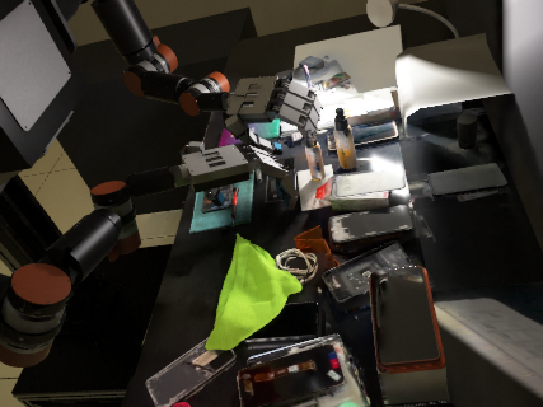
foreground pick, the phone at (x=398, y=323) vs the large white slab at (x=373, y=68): phone
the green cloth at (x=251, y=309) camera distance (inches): 36.0
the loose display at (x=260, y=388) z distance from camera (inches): 30.6
